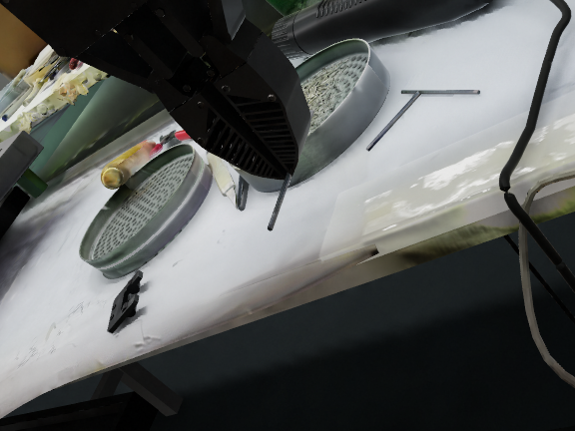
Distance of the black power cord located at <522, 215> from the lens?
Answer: The camera is separated from the black power cord located at <522, 215> by 31.6 cm.
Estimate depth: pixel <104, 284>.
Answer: As far as I can tell, pixel <104, 284> is 57.0 cm from the camera.
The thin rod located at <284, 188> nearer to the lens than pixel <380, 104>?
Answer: Yes
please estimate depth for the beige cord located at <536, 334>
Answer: The camera depth at the beige cord located at <536, 334> is 34.0 cm.
